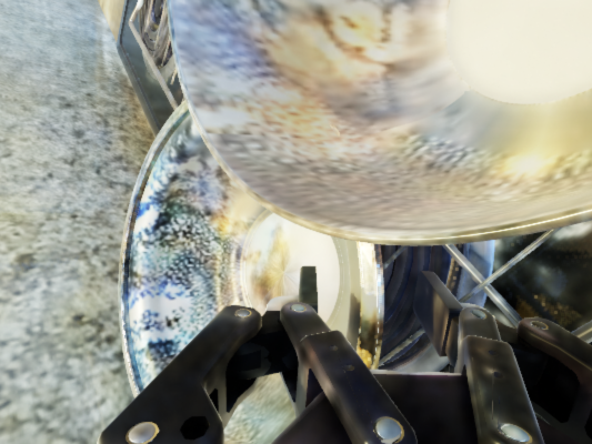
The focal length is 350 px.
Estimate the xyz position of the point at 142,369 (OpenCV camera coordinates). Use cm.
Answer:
(-11.2, 10.8, 26.9)

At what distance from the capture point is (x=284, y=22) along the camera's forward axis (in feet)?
0.532

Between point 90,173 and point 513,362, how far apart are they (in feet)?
1.637

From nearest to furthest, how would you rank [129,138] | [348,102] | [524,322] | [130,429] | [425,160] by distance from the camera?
1. [130,429]
2. [524,322]
3. [425,160]
4. [348,102]
5. [129,138]

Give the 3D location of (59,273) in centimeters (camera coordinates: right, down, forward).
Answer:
(-22.8, 5.0, 35.9)

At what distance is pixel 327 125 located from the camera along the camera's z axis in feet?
0.503

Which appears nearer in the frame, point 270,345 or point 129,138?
point 270,345

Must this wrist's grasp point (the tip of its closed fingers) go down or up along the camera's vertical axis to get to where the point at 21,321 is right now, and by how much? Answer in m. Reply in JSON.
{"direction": "down", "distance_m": 0.054}

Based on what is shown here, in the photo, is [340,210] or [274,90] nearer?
[340,210]

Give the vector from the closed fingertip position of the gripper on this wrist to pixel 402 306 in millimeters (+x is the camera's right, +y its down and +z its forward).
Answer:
(31, 21, 41)

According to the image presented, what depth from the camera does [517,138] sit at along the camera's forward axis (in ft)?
0.471

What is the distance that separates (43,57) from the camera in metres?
0.584

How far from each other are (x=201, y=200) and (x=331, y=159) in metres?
0.188

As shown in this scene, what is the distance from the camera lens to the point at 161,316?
0.291m

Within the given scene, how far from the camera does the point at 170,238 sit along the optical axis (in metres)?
0.302

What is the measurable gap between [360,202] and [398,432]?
56 mm

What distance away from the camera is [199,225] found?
0.308 m

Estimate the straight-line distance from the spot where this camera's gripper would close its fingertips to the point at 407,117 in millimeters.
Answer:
83

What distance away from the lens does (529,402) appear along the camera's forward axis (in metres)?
0.077

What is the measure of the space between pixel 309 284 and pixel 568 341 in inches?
3.49

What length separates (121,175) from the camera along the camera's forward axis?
0.487 meters

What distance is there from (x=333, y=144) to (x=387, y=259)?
10.1 cm

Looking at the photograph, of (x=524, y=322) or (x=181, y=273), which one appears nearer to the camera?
(x=524, y=322)

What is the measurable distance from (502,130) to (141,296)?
272 millimetres

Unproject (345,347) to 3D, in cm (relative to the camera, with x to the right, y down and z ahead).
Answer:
(1.3, 3.3, 9.3)

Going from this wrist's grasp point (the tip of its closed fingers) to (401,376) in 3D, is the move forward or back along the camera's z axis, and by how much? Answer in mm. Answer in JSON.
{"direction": "back", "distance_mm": 78}

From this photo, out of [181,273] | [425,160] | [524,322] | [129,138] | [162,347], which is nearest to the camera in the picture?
[524,322]
